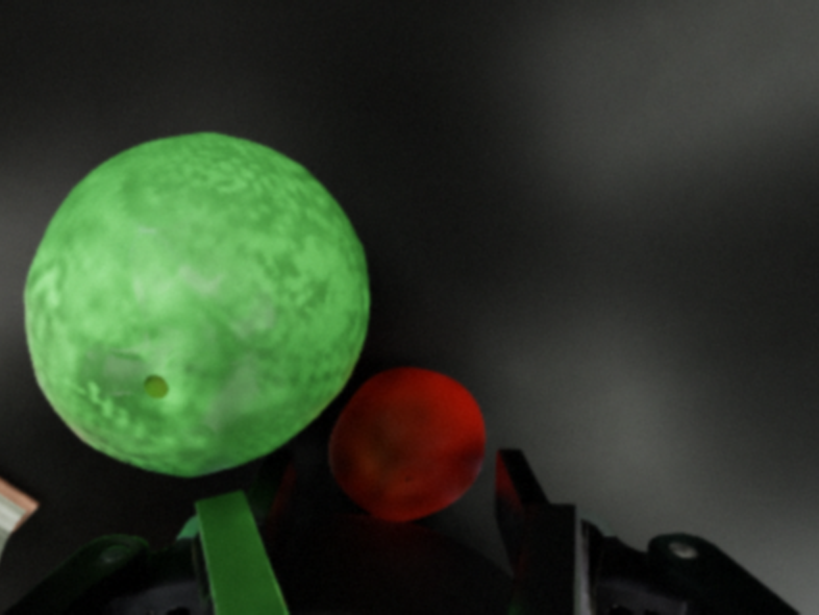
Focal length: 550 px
farther object (the green ball @ (254, 296) | the small red ball @ (437, 448))	The small red ball.
gripper opening for the green ball @ (254, 296)	70 millimeters.
object width the small red ball @ (437, 448)	45 millimeters.
